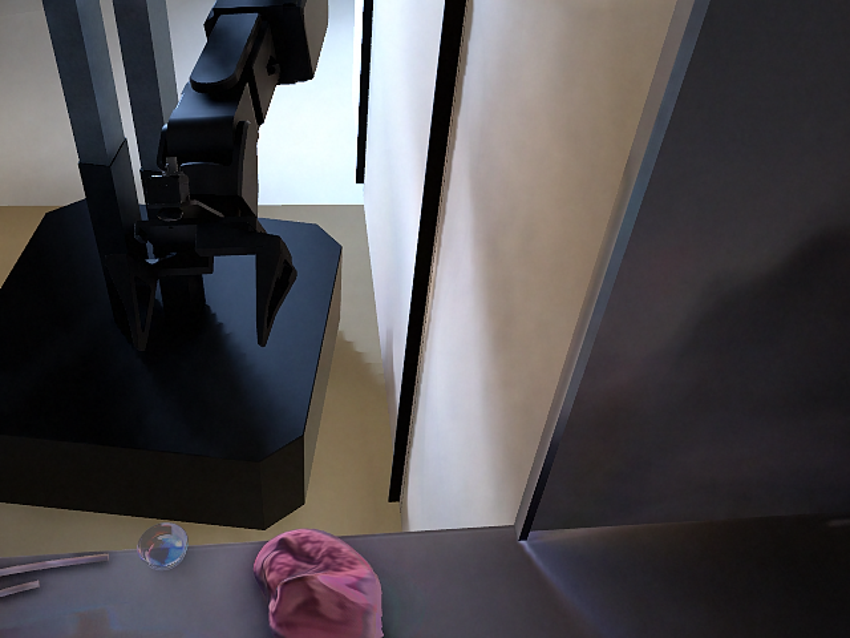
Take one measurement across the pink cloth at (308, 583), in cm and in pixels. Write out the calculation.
Physical span ≈ 9.8 cm
Edges: (257, 583), (379, 583)
Span in the image = 379 − 257 = 122 px
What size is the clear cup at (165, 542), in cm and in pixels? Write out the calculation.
Physical span ≈ 4.0 cm
Edges: (145, 563), (181, 527)
Span in the image = √((181 − 145)² + (563 − 527)²) = 51 px
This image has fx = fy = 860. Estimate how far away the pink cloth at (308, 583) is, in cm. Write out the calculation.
Depth = focal length × physical span ÷ span in the image = 860 × 9.8 ÷ 122 = 69.1 cm
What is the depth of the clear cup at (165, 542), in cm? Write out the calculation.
Depth = focal length × physical span ÷ span in the image = 860 × 4.0 ÷ 51 = 67.5 cm
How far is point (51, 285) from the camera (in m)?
1.61
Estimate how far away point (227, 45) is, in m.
0.81
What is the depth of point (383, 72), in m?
1.73
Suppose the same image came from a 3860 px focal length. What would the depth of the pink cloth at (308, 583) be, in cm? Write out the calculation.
Depth = focal length × physical span ÷ span in the image = 3860 × 9.8 ÷ 122 = 310.1 cm
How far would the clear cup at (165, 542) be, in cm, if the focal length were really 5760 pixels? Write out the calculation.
Depth = focal length × physical span ÷ span in the image = 5760 × 4.0 ÷ 51 = 451.8 cm
